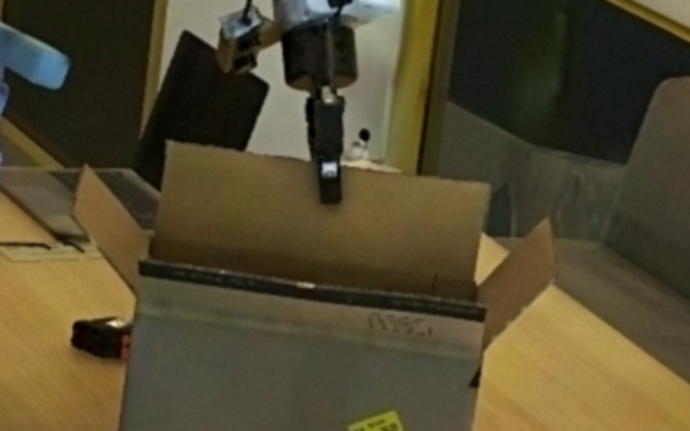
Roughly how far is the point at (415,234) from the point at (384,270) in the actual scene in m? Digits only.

0.05

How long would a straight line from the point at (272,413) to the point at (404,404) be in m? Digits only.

0.13

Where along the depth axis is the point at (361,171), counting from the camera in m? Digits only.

3.53

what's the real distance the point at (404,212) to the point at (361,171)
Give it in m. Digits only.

0.06

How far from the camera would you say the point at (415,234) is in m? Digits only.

3.51

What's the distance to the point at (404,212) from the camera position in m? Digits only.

3.52

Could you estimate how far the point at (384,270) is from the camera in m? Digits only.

3.50

